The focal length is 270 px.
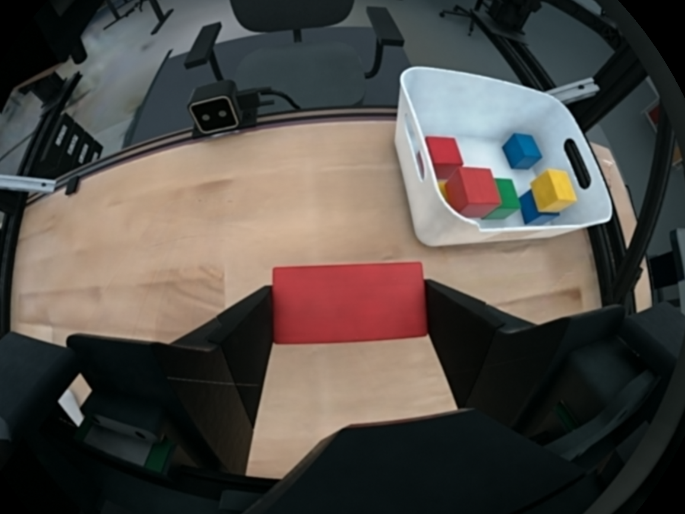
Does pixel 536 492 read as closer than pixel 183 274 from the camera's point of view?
Yes

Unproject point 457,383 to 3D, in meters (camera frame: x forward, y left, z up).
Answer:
(0.078, -0.039, -0.042)

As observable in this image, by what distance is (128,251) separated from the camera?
0.694 feet

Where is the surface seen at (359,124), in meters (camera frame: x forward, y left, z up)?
(0.252, -0.018, 0.135)

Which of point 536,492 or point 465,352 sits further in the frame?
point 465,352

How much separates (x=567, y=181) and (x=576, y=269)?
11.3 cm

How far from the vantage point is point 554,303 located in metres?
0.22

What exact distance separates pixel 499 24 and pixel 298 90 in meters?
0.67

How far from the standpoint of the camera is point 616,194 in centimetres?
26.1

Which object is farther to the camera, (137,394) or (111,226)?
(111,226)

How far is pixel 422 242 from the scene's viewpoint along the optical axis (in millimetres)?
219

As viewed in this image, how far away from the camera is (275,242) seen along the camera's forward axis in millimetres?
219

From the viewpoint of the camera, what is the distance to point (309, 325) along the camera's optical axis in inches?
3.87

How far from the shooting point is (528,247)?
22.8 centimetres

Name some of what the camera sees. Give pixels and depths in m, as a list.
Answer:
- yellow cube [551,190]: 0.180 m
- blue cube [518,147]: 0.224 m
- red cube [481,200]: 0.169 m
- long red block [362,318]: 0.100 m

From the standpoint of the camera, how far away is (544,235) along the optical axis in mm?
213

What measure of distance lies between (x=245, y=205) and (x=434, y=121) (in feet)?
0.65

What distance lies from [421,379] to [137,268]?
27.8 cm
